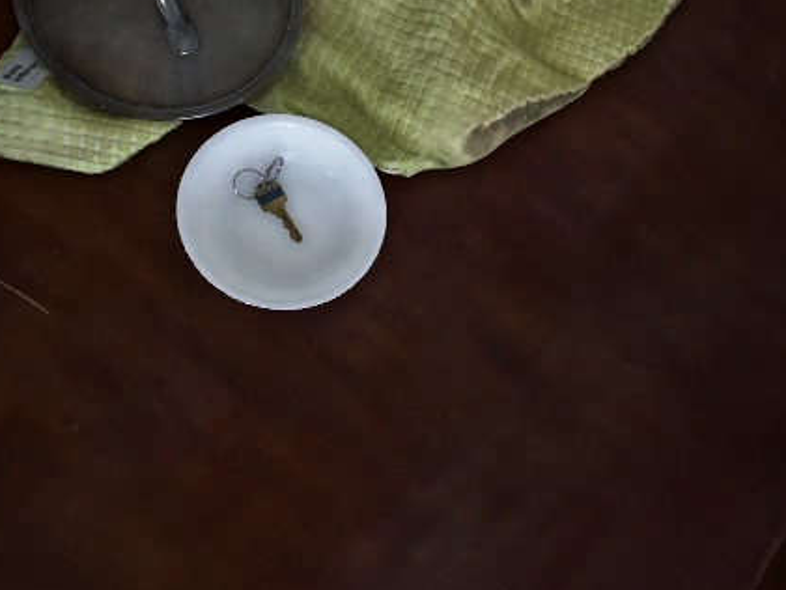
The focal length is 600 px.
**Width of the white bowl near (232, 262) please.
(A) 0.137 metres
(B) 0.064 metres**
A

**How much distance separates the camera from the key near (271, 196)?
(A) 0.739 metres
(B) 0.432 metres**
B

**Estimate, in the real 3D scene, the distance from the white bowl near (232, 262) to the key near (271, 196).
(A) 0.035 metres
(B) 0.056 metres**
B

